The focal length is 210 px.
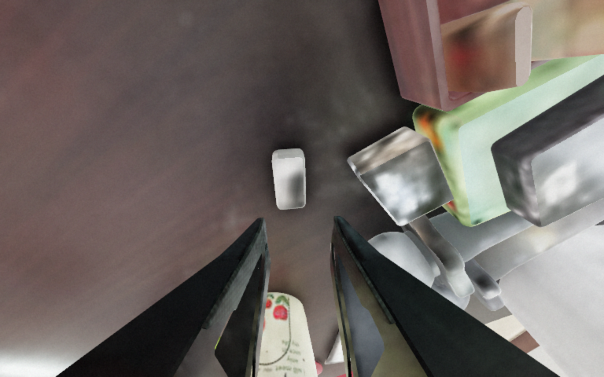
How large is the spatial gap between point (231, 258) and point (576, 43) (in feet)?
0.463

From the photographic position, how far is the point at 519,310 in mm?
229

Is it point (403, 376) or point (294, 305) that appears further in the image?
point (294, 305)

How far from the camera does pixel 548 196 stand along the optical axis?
106mm

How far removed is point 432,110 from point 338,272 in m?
0.104

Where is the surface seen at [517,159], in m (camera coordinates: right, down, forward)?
(0.101, -0.014, 0.098)

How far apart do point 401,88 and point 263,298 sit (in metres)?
0.133

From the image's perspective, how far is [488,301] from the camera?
0.529ft

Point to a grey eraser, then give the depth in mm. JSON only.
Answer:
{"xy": [288, 177], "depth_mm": 138}

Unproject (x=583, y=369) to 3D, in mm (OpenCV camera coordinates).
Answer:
(239, 154, 177)

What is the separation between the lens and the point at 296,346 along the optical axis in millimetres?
182

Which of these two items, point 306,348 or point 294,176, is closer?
point 294,176

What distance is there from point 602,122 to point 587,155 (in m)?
0.016

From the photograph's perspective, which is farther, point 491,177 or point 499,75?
point 491,177

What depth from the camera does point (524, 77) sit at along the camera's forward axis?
0.081 metres

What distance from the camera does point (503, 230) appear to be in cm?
14.2

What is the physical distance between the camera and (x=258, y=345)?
75 millimetres

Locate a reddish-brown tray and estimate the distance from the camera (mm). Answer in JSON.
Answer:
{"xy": [412, 46], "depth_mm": 95}

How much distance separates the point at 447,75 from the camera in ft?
0.320
